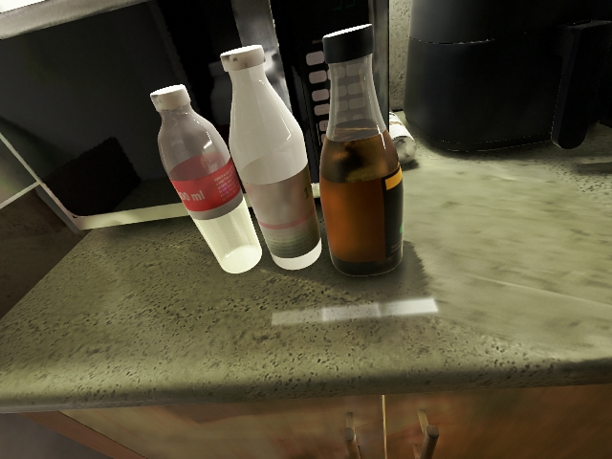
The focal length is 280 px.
The depth of the plastic bottle at <288, 194> is 9.9 inches.
The spot at pixel <211, 211> sits 10.5 inches from the camera.
The camera is separated from the spot at pixel <433, 134> by 17.9 inches.
The photo places the spot at pixel <358, 142> at a depth of 8.4 inches.
From the lens, the spot at pixel <582, 364> is about 7.7 inches away.
Seen from the camera, the spot at pixel <83, 146> lies further off than the spot at pixel <235, 65> by about 5.6 inches.
The z-distance from the camera to the spot at pixel <275, 241> is 11.3 inches.
Measured point to point, the plastic bottle at <288, 194> and the spot at pixel <83, 146> are 11.2 inches apart.
